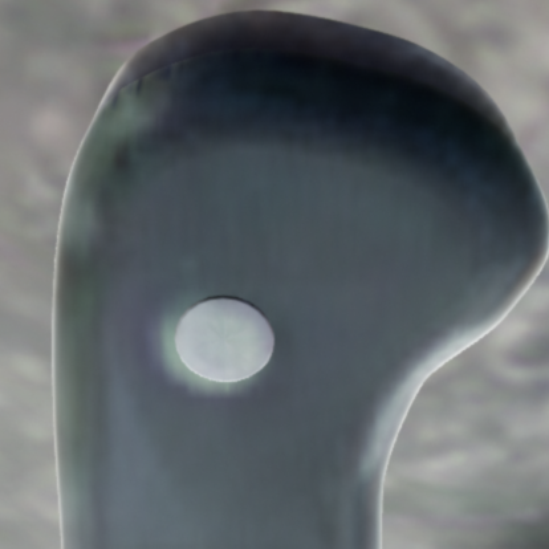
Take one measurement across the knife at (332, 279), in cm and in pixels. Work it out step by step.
Real size ≈ 3.1 cm
Endpoints: (54, 279), (535, 279)
Apparent size = 535 − 54 = 481 px
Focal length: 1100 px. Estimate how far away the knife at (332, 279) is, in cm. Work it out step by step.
Distance from the camera = focal length × real size ÷ apparent size = 1100 × 3.1 ÷ 481 = 7.1 cm
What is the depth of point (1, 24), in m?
0.152
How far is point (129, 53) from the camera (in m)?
0.153
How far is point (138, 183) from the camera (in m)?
0.067
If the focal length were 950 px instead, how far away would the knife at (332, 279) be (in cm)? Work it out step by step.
Distance from the camera = focal length × real size ÷ apparent size = 950 × 3.1 ÷ 481 = 6.1 cm
